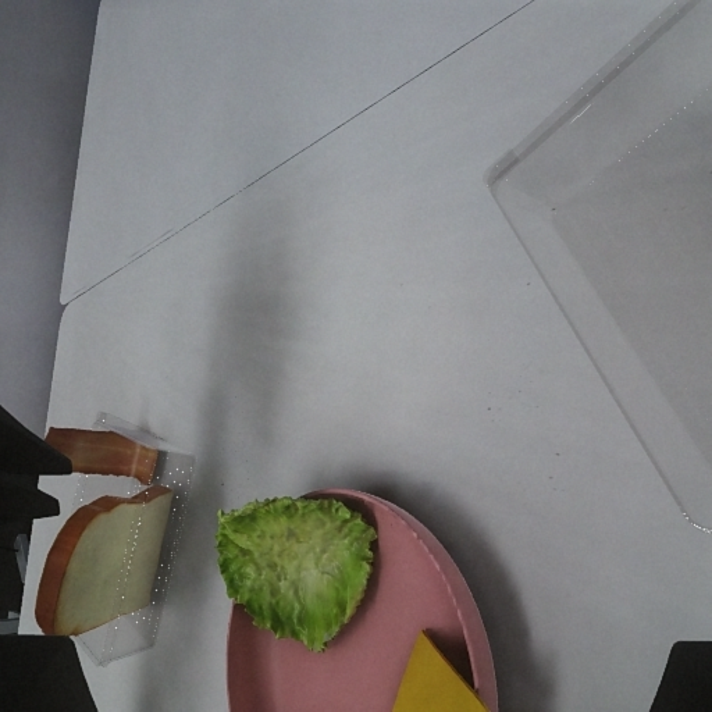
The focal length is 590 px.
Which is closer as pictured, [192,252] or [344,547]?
[344,547]

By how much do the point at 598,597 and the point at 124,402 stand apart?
55.4 cm

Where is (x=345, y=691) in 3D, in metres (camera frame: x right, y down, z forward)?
(-0.006, 0.208, 0.366)

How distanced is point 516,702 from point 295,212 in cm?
39.1

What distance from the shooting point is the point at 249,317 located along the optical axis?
52.9 centimetres

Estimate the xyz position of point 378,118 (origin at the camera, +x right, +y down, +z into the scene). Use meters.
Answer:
(0.018, -0.183, 0.456)

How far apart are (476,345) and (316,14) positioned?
382 millimetres

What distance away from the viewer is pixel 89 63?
1025mm

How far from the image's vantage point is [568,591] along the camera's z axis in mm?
288

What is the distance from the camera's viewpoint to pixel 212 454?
1.737 ft

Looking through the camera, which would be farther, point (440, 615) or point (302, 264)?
point (302, 264)

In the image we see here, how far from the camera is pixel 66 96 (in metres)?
0.980

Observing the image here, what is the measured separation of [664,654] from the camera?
254 mm

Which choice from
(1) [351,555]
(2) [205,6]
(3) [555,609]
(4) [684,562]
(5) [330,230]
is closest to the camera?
(4) [684,562]

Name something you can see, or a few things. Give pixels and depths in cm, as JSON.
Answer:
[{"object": "green lettuce leaf", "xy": [278, 541], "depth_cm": 38.6}, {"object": "bread slice", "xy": [63, 591], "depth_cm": 42.5}]

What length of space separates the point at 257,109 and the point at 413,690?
0.522 meters

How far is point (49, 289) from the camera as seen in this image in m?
0.894

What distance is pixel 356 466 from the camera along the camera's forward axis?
0.402 m
